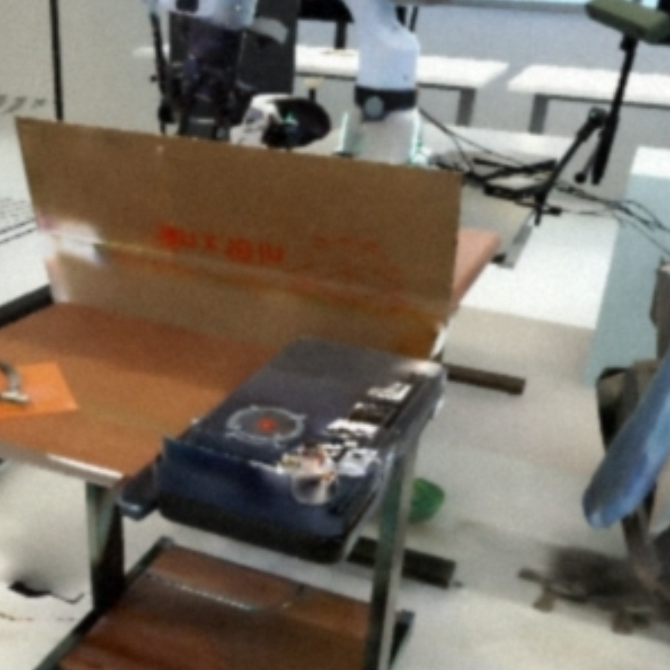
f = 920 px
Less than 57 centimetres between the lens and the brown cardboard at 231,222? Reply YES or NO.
NO
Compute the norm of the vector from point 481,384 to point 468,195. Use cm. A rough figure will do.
around 97 centimetres
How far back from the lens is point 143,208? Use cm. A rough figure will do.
around 121 centimetres
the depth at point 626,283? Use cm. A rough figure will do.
around 274 centimetres
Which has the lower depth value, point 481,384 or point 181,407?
point 181,407
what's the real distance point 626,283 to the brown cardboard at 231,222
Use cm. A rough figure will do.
around 183 centimetres
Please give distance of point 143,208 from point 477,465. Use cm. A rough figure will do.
around 138 centimetres
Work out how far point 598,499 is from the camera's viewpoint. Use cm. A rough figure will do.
around 138 centimetres
